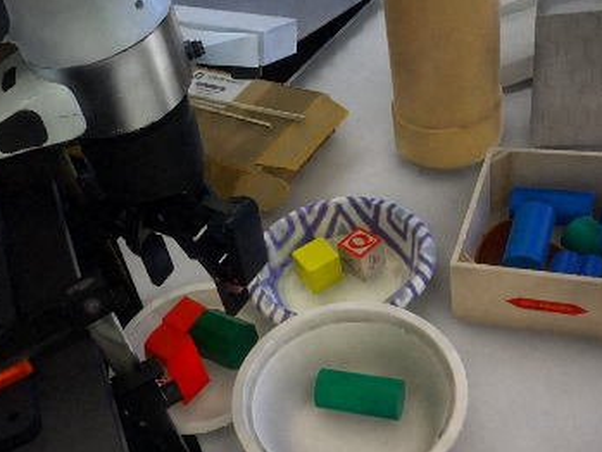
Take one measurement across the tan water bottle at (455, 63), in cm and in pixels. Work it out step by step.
Actual span ≈ 8.8 cm
Edges: (389, 65), (499, 62)
Span in the image = √((499 - 389)² + (65 - 62)²) = 110 px
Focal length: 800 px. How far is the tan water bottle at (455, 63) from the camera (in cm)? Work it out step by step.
Distance = focal length · actual span / span in the image = 800 · 8.8 / 110 = 64.0 cm
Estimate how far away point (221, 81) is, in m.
0.831
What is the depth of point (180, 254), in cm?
74.6
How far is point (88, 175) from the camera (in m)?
0.551
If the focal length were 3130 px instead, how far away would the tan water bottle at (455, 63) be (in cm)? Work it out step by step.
Distance = focal length · actual span / span in the image = 3130 · 8.8 / 110 = 250.4 cm
